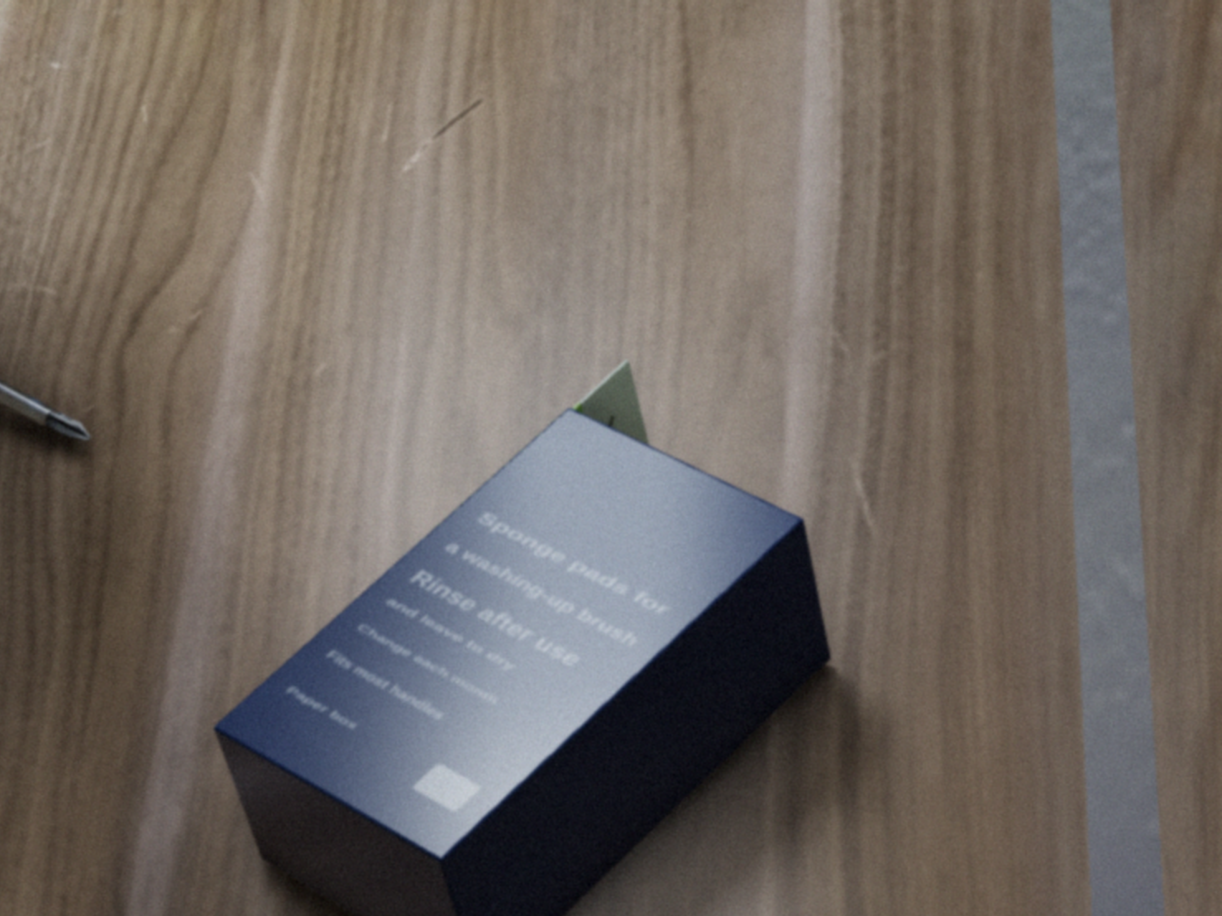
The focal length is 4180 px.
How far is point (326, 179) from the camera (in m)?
1.331
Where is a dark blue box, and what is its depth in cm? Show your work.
Location: (516, 639)
Edges: (316, 891), (735, 487)
Apparent size = √((735 - 316)² + (891 - 487)²) = 582 px
True size ≈ 15.5 cm
Depth = focal length × true size / apparent size = 4180 × 15.5 / 582 = 111.3 cm
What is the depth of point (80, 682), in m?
1.205
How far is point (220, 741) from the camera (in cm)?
110.3
